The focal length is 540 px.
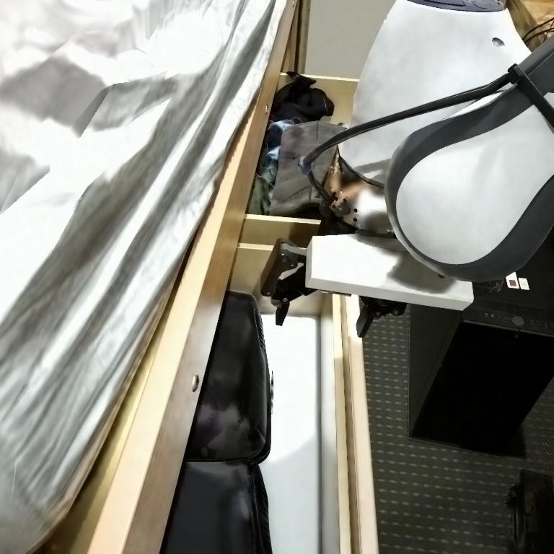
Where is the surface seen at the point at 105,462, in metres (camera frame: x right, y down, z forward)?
(-0.110, 0.119, 0.346)

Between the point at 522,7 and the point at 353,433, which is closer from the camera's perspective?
the point at 353,433

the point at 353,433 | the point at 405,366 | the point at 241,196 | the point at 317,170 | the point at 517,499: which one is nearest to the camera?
the point at 353,433

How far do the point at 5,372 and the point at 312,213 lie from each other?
73.4 centimetres

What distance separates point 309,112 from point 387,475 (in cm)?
91.5

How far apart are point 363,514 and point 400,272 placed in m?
0.25

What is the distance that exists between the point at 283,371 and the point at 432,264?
1.838 feet

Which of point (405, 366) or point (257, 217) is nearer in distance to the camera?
point (257, 217)

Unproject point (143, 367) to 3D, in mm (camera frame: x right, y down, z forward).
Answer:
(-100, 67, 401)

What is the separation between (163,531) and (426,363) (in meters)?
1.05

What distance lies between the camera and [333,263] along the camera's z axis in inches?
16.26

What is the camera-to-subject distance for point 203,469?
2.188 ft

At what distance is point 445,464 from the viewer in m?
1.36

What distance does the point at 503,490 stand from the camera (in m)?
1.32

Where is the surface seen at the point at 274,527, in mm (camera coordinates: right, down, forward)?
(-3, 316, 678)

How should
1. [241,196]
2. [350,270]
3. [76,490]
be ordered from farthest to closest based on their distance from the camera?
[241,196] > [350,270] > [76,490]

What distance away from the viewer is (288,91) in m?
1.32

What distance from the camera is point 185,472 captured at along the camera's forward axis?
65.8 centimetres

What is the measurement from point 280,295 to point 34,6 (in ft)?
1.14

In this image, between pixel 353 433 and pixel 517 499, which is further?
pixel 517 499

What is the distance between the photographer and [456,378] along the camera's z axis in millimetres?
1213

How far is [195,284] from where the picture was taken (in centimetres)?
44.2

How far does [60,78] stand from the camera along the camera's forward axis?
251mm
